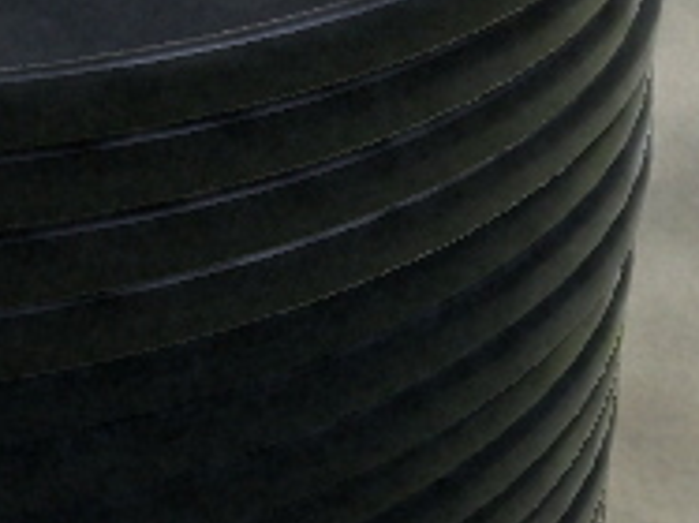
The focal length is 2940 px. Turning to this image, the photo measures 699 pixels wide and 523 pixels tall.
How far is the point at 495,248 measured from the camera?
1.103 ft

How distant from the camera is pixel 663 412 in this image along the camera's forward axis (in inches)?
25.42

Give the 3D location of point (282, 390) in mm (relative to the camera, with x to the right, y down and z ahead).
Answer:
(-7, 14, 315)

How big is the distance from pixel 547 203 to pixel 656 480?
283mm

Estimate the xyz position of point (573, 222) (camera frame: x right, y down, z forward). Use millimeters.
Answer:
(27, -5, 354)

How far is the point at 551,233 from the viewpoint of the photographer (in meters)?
0.350

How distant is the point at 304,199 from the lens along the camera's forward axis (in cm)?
30.6

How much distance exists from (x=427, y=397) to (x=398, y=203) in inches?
1.04

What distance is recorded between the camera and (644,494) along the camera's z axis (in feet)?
2.015

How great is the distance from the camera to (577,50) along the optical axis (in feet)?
1.129

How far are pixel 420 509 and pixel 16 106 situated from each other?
85 millimetres

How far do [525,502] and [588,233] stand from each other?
3.5cm

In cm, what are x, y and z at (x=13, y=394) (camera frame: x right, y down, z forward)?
(-3.4, 1.3, 29.7)

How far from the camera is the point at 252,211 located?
0.990 ft

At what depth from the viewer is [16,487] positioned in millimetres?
300

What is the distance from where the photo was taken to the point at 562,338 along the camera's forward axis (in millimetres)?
356
